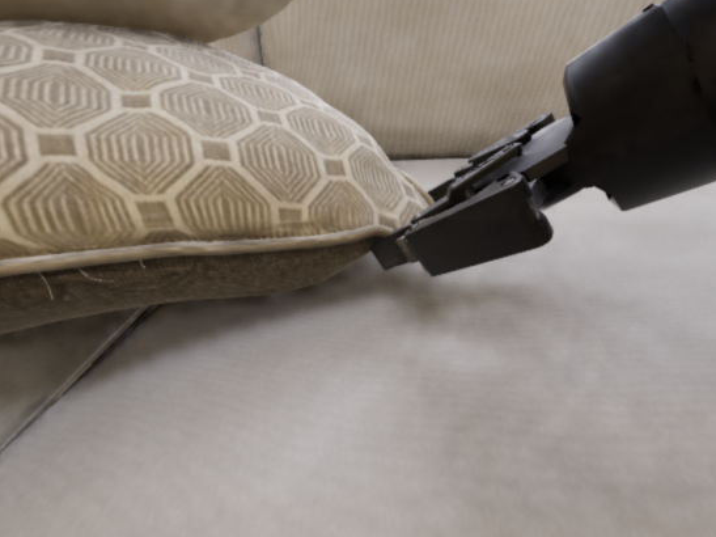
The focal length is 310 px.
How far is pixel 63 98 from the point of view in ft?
0.483

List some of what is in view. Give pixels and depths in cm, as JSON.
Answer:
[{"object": "patterned beige pillow", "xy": [41, 186], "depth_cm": 13.3}]

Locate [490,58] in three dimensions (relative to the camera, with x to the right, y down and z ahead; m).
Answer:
(0.199, -0.317, 0.480)

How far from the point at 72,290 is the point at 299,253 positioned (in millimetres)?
111

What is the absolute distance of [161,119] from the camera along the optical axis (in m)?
0.157

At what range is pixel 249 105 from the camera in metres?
0.186

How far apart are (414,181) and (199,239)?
16.6 centimetres

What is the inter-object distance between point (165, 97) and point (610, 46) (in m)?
0.201

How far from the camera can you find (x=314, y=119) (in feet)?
0.670

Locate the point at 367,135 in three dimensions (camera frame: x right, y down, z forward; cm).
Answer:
(0.7, -9.7, 22.9)

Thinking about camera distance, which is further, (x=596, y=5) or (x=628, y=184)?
(x=596, y=5)

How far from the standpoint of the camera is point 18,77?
145 millimetres

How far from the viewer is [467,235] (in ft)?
0.445

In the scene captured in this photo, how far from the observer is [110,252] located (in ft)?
0.469

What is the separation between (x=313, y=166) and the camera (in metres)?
0.184

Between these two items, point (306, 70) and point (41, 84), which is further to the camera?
point (306, 70)

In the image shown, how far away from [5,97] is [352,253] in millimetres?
177

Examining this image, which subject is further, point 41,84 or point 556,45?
point 556,45
